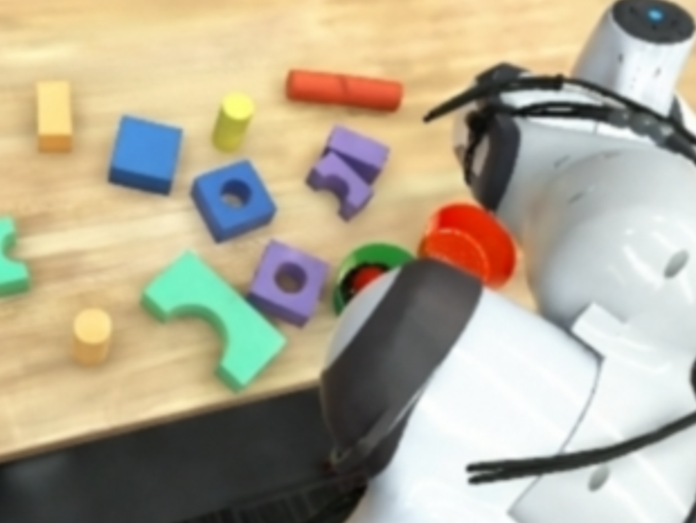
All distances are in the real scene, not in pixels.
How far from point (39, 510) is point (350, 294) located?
1.083 m

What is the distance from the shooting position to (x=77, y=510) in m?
1.641

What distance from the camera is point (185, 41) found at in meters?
1.037

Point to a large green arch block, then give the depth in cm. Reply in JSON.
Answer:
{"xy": [242, 364], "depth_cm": 83.1}

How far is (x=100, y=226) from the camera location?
0.885m

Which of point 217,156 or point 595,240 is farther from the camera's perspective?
point 217,156

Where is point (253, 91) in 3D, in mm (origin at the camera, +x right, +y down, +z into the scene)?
(-129, -225, 1038)

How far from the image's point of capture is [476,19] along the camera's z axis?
1.227 m

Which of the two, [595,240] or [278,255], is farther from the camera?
[278,255]

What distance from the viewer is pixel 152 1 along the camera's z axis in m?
1.048

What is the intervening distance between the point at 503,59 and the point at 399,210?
33.3 cm

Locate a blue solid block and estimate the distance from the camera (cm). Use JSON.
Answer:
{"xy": [134, 161], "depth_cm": 89.3}

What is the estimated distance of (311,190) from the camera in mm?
1001

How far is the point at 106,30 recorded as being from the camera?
39.54 inches

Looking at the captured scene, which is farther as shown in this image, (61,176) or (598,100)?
(61,176)

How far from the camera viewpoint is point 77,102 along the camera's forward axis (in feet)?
3.100

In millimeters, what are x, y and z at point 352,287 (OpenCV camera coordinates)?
(2, 31, 935)

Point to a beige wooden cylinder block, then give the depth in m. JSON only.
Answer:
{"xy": [100, 325], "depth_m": 0.757}

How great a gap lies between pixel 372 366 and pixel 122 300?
0.561 metres

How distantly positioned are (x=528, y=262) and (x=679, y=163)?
0.096 meters
